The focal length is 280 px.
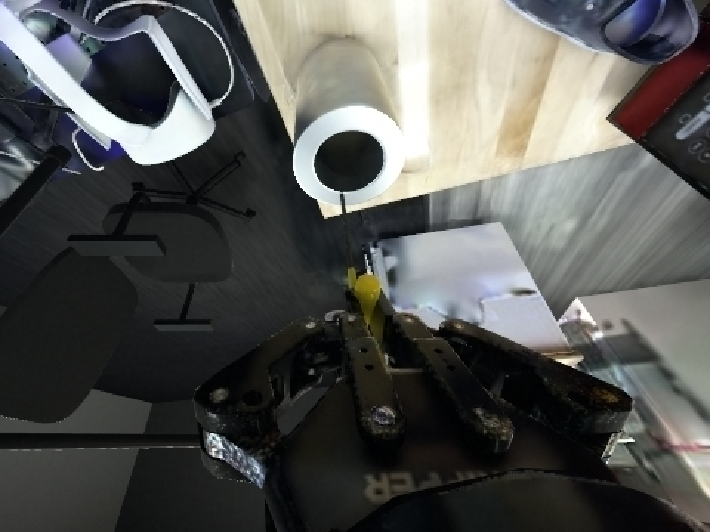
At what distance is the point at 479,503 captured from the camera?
3.8 cm

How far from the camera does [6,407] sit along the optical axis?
66.3cm

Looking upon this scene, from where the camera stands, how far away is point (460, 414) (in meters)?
0.08

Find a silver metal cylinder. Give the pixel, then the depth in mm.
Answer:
[363, 164], 300 mm

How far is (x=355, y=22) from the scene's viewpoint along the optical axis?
11.72 inches

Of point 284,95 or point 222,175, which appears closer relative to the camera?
point 284,95

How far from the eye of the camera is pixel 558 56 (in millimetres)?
361

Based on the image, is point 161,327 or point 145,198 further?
point 161,327

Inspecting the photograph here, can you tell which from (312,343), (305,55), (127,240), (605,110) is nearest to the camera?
(312,343)

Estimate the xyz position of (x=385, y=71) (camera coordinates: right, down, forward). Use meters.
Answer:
(0.030, -0.227, 0.340)

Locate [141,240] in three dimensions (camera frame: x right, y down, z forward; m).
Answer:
(-0.639, -0.078, 0.750)

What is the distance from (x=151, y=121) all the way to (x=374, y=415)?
1.855ft

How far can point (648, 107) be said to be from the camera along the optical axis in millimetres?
361

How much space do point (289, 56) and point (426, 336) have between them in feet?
1.12

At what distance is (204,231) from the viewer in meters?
1.04

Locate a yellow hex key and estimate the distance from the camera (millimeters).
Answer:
(372, 282), 149 millimeters

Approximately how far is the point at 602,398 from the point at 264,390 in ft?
0.33

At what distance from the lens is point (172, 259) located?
3.758ft

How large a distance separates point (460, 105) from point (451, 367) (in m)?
0.39
